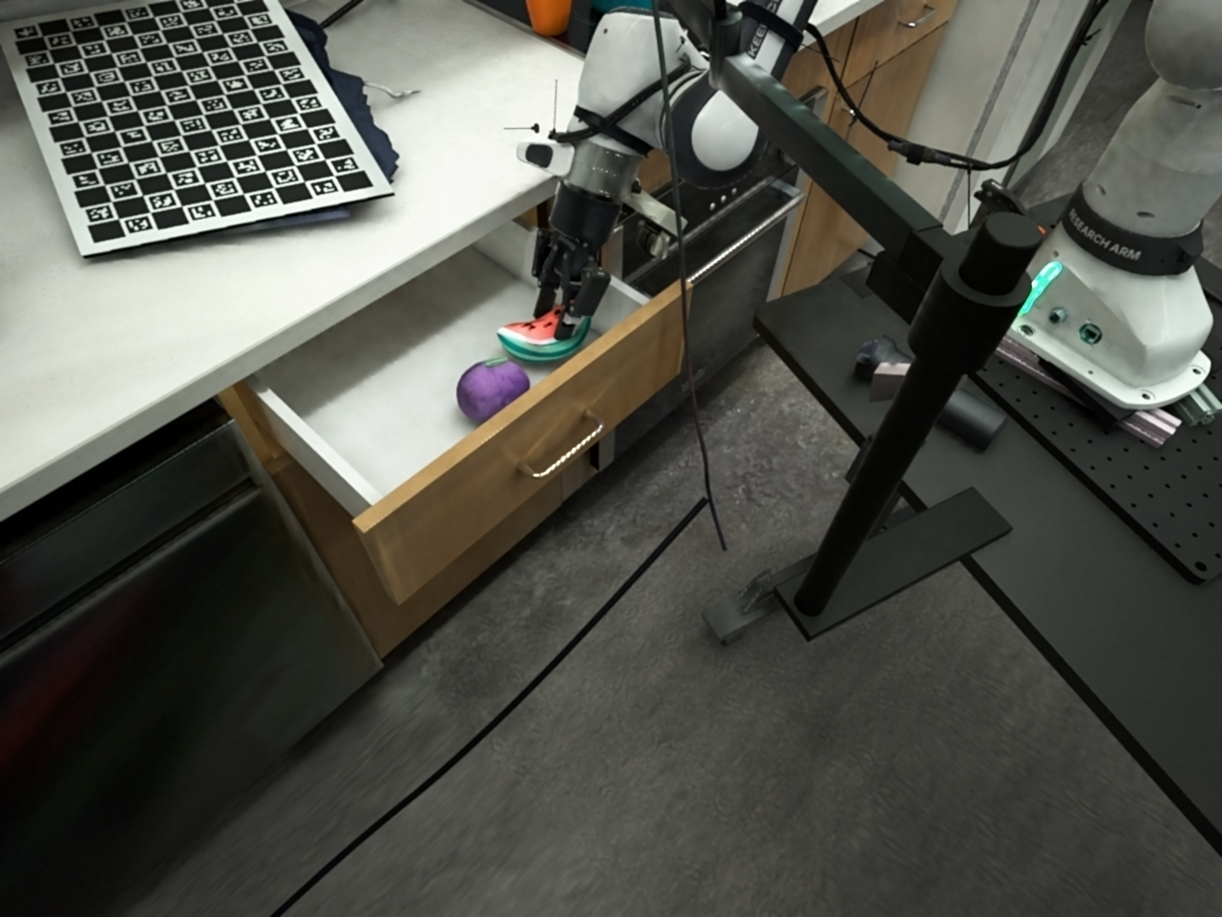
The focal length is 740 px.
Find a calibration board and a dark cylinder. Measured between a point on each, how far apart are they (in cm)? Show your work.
Calibration board: at (284, 150), depth ~ 83.7 cm
Dark cylinder: at (979, 432), depth ~ 76.5 cm
Difference in the image plane ~ 81.4 cm
Depth difference = 83.7 - 76.5 = 7.2 cm
Total distance = sqrt(difference in the image plane**2 + depth difference**2) = sqrt(81.4**2 + 7.2**2) = 81.7 cm
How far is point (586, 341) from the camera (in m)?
0.968
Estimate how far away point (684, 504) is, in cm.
167.6
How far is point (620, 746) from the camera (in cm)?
136.2
